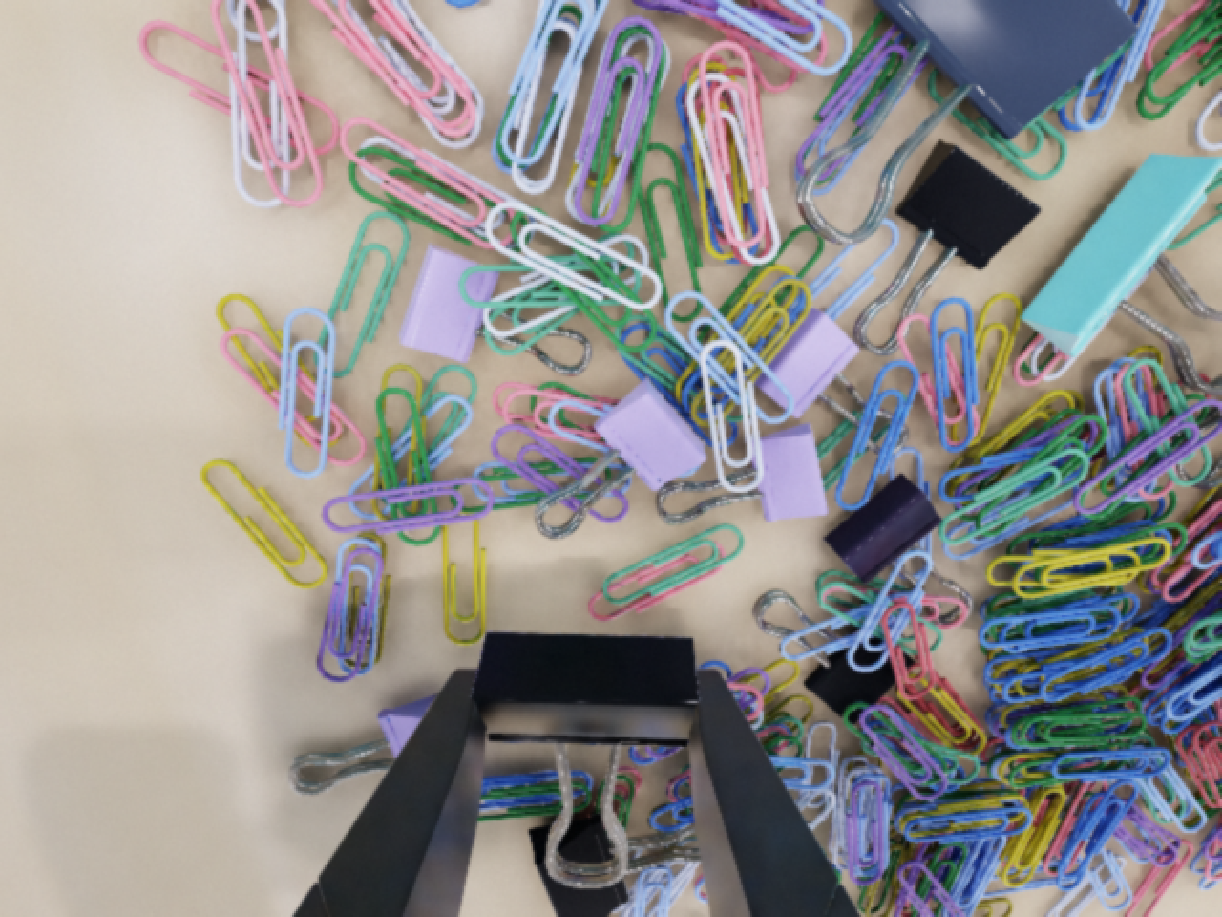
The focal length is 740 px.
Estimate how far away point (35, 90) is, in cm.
10.7
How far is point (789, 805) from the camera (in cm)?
9.0
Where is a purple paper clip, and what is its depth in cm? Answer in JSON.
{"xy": [1167, 463], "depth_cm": 13.2}
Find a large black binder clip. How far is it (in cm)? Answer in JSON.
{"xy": [642, 681], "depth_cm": 10.7}
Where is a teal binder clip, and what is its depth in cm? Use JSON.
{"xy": [1108, 260], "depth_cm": 11.9}
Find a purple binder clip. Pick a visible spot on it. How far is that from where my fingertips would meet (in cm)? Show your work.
Where the fingertips would meet: at (577, 686), depth ≈ 11.5 cm
Purple binder clip: at (802, 358), depth ≈ 12.5 cm
Ahead = object depth - fingertip depth = 12.5 - 11.5 = 1.0 cm
Right of the fingertips ≈ 3.7 cm
Down from the fingertips ≈ -5.2 cm
Straight-line distance = sqrt(ahead^2 + right^2 + down^2) = sqrt(1.0^2 + 3.7^2 + (-5.2)^2) = 6.5 cm
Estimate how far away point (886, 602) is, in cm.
13.9
